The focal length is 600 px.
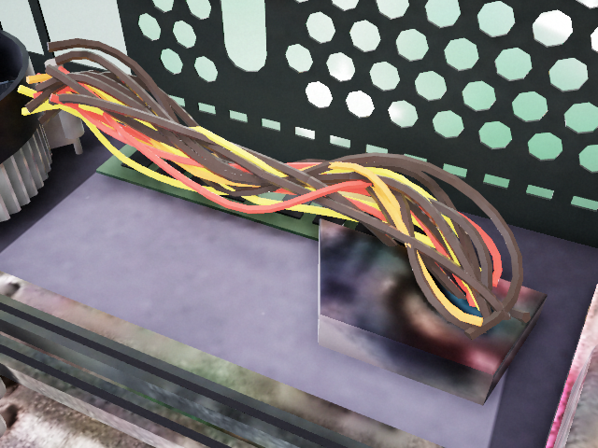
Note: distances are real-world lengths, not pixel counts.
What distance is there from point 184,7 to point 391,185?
10.1 centimetres

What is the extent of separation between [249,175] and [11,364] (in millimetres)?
83

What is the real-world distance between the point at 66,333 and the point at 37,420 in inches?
0.90

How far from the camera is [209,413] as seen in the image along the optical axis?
147 mm

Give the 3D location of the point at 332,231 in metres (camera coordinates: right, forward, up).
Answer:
(0.010, 0.186, -0.002)

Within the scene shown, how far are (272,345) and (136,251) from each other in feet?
0.196

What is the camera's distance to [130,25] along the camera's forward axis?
226 millimetres

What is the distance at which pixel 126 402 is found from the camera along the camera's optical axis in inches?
5.77

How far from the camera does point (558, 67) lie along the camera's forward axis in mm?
348

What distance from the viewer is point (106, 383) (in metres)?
0.151

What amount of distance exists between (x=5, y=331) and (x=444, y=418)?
4.83 inches

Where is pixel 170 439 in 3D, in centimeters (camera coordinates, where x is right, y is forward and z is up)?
(-3.0, 14.0, -5.0)

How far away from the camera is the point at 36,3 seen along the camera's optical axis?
0.240m

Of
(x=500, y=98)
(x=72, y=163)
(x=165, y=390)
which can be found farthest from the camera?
(x=72, y=163)

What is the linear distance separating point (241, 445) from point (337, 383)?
0.034 metres

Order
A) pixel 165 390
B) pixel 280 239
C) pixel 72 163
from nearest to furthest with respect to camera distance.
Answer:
pixel 165 390 < pixel 280 239 < pixel 72 163

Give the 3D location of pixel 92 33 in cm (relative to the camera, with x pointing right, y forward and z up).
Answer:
(-8.2, 23.8, 7.5)

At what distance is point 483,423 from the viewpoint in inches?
6.01

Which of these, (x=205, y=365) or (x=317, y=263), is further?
(x=317, y=263)

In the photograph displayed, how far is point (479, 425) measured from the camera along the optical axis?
0.152m

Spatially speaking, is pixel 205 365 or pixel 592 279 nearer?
pixel 205 365

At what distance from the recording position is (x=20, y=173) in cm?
20.7
